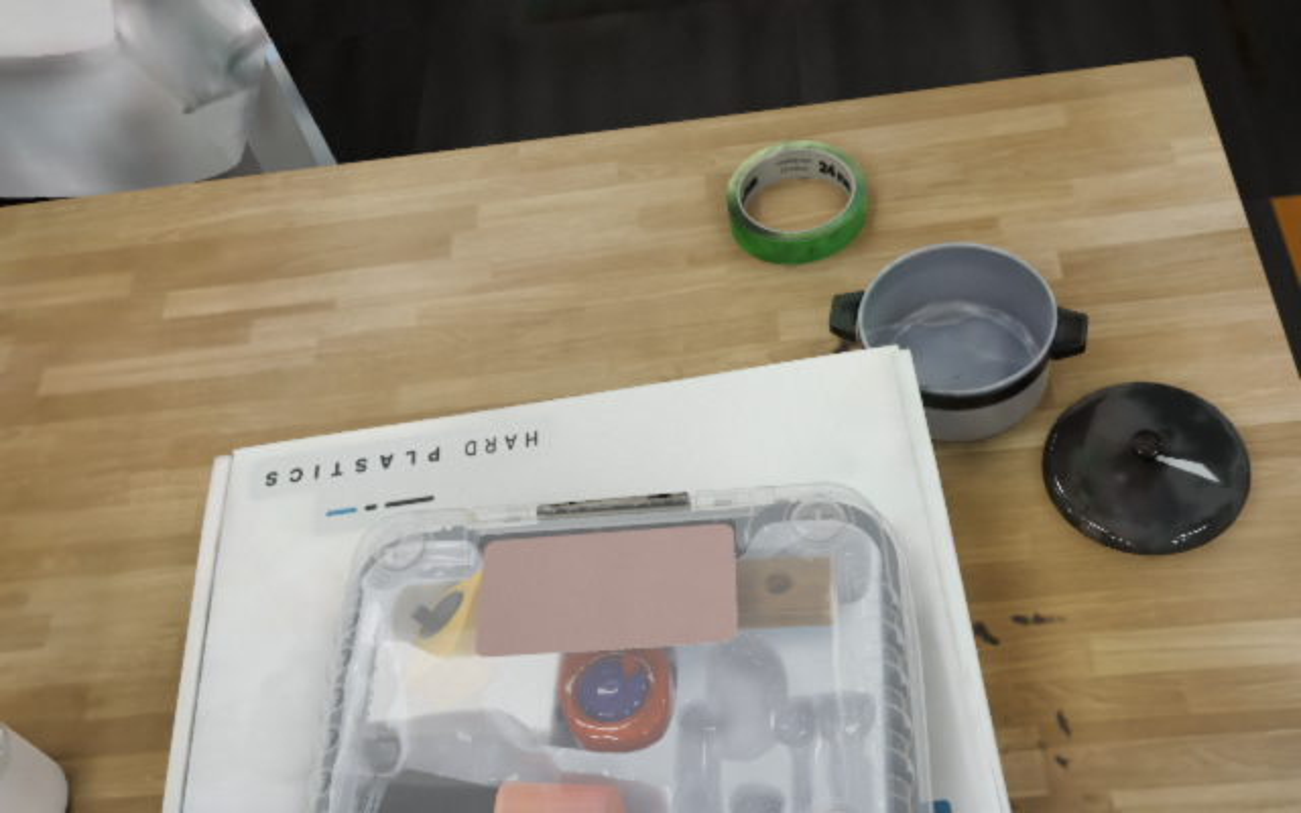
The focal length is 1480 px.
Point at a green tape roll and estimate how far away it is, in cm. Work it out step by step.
Pixel: (777, 244)
Edge pixels: (727, 202), (865, 202)
Size in pixels = 865 − 727 = 138 px
Physical size ≈ 9.9 cm
Depth = focal length × physical size ÷ size in pixels = 1480 × 9.9 ÷ 138 = 106.2 cm
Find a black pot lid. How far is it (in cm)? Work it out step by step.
Pixel: (1108, 444)
Edge pixels: (1040, 468), (1250, 468)
Size in pixels = 1250 − 1040 = 210 px
Physical size ≈ 12.2 cm
Depth = focal length × physical size ÷ size in pixels = 1480 × 12.2 ÷ 210 = 86.0 cm
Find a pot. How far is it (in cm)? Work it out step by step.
Pixel: (972, 354)
Edge pixels: (896, 258), (1036, 406)
Size in pixels = √((1036 − 896)² + (406 − 258)²) = 204 px
Physical size ≈ 13.1 cm
Depth = focal length × physical size ÷ size in pixels = 1480 × 13.1 ÷ 204 = 95.0 cm
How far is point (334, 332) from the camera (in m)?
1.097
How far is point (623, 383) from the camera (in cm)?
102.3
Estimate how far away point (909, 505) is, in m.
0.798
